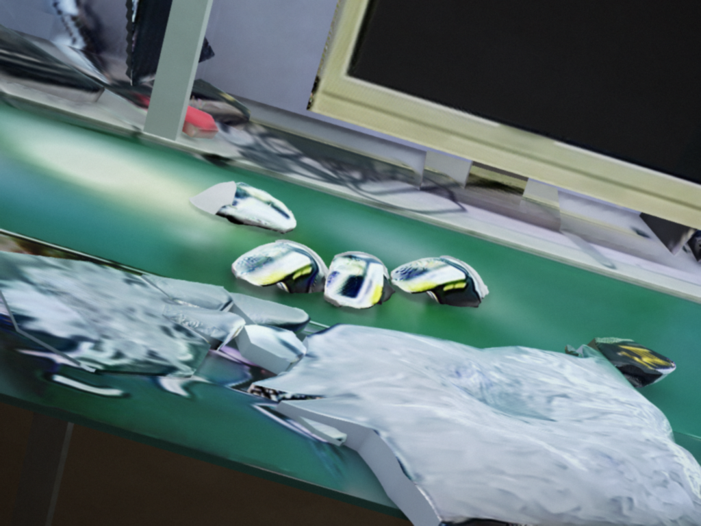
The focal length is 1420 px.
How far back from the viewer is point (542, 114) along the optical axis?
1877mm

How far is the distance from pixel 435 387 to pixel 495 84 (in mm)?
641

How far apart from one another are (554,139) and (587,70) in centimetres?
10.1

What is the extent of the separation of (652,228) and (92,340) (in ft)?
3.343

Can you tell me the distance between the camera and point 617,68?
6.048ft

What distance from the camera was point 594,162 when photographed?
1893mm

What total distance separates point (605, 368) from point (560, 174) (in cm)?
45.6

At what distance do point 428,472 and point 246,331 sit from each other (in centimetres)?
26.9

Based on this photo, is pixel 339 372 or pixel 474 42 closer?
pixel 339 372

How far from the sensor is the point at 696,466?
134.6 cm

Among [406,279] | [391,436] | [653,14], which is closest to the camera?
[391,436]

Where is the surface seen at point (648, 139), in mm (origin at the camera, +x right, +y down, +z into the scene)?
(394, -163, 1873)

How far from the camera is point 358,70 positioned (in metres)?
1.884

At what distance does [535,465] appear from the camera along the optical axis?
126.1 centimetres

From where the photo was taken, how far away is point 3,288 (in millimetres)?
1377

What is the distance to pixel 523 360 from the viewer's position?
1.477 m

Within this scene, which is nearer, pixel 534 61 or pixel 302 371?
pixel 302 371

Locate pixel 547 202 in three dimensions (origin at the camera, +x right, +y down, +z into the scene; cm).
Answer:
(28.0, -8.6, 201.8)

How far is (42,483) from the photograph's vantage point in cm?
162.3

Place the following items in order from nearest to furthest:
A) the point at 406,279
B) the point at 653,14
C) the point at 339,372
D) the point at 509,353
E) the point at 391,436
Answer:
the point at 391,436
the point at 339,372
the point at 509,353
the point at 406,279
the point at 653,14

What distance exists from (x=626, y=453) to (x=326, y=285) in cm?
40.3

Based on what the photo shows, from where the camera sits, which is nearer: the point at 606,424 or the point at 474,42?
the point at 606,424

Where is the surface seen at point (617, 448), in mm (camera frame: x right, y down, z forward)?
(250, 174, 1330)
